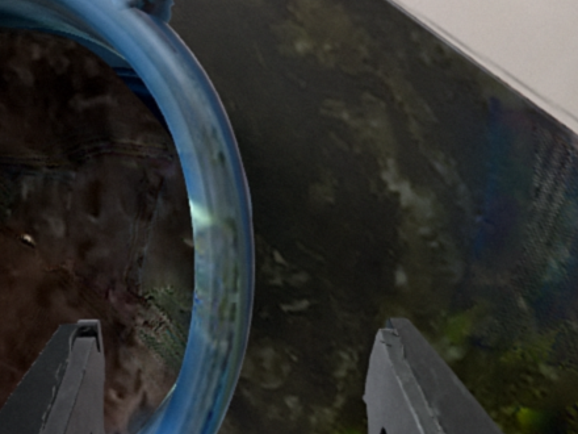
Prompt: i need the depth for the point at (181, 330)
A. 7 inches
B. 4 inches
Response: A.

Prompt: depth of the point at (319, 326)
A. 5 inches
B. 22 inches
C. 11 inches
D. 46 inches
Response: C.

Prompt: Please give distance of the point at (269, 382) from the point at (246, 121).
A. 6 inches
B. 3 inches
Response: B.

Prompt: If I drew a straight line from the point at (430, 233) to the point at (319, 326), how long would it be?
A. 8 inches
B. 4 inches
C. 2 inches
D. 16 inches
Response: C.

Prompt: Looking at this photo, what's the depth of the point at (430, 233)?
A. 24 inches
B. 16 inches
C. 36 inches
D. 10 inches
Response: D.

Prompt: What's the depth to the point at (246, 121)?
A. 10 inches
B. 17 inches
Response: A.

